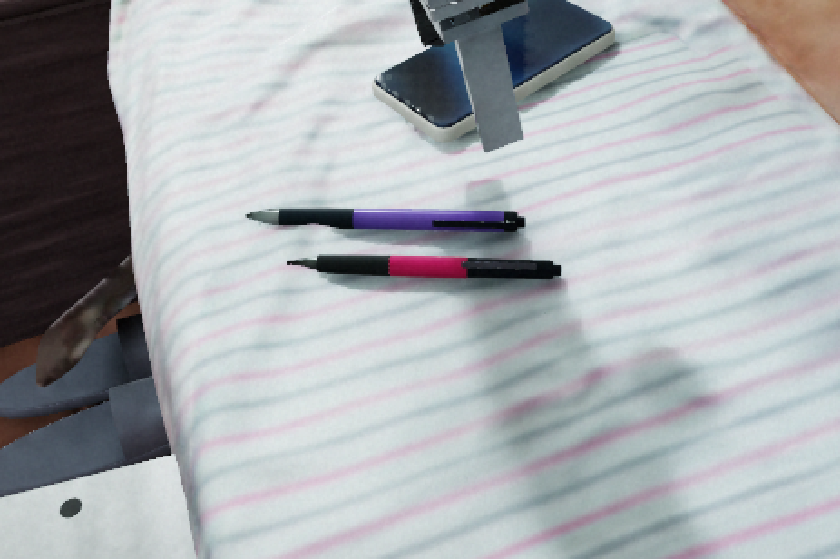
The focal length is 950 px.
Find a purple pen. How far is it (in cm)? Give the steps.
Location: (487, 224)
Edge pixels: (354, 220), (525, 220)
Apparent size = 525 - 354 = 171 px
True size ≈ 8.9 cm
Distance from the camera = focal length * true size / apparent size = 950 * 8.9 / 171 = 49.4 cm
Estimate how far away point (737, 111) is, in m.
0.582
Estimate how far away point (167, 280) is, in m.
0.485
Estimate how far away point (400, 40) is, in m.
0.647
